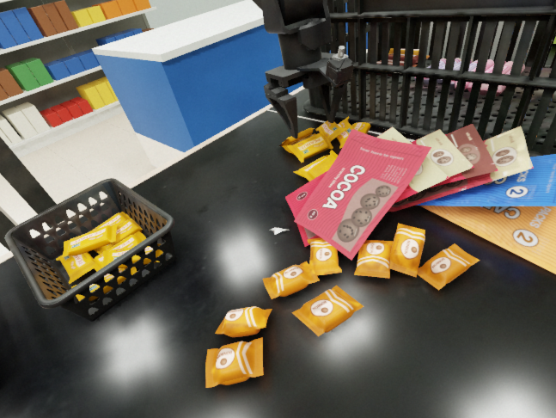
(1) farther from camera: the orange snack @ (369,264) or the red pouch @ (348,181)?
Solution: The red pouch, I'd say.
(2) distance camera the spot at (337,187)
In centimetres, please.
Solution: 38.9 cm.
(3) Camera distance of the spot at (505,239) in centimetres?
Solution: It's roughly 33.1 cm from the lens.
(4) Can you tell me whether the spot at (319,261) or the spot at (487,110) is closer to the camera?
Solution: The spot at (319,261), by the look of it.
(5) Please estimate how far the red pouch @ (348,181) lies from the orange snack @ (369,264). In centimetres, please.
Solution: It comes to 11.3 cm.
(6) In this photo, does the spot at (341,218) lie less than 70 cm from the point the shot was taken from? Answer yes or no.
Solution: yes
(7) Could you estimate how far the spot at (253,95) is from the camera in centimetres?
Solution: Depth: 193.3 cm.
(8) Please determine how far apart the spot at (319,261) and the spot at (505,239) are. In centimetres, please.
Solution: ~20.5 cm
